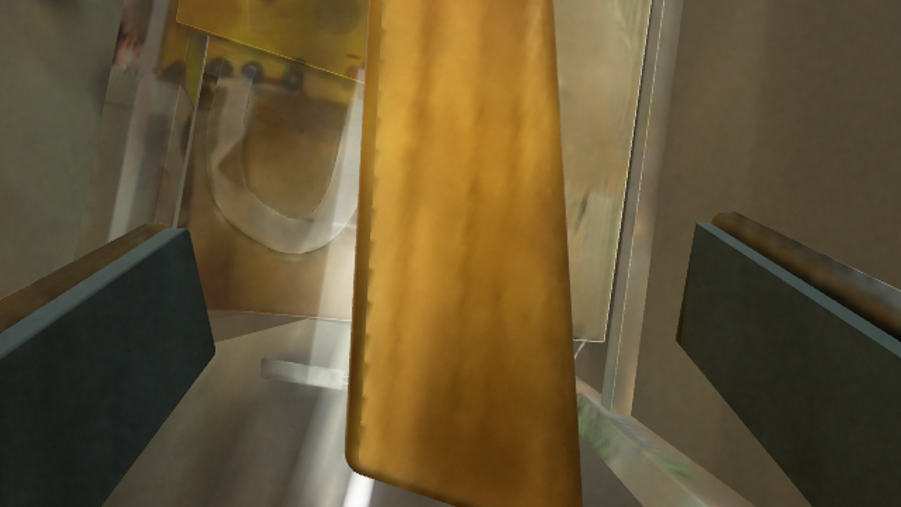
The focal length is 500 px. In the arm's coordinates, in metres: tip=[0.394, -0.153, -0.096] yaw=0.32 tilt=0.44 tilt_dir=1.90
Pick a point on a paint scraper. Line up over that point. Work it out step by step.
Paint scraper: pixel (486, 83)
Spot straight below the gripper: (444, 287)
Offset right in the picture ≈ 0.008 m
Offset up in the picture ≈ 0.033 m
Picture right, in the arm's axes = (cos(yaw), sin(yaw)) = (cos(0.32), sin(0.32)) = (0.949, 0.315)
Picture up, in the arm's axes = (-sin(yaw), cos(yaw)) = (-0.315, 0.949)
Move = offset right × picture right + offset up × picture up = 0.008 × (0.949, 0.315) + 0.033 × (-0.315, 0.949) = (-0.003, 0.034) m
New position = tip + move = (0.394, -0.153) + (-0.003, 0.034) = (0.391, -0.119) m
Length of the move = √((-0.003)² + 0.034²) = 0.034 m
Lined up before moving (within 0.02 m)? 0.034 ≥ 0.02, so no
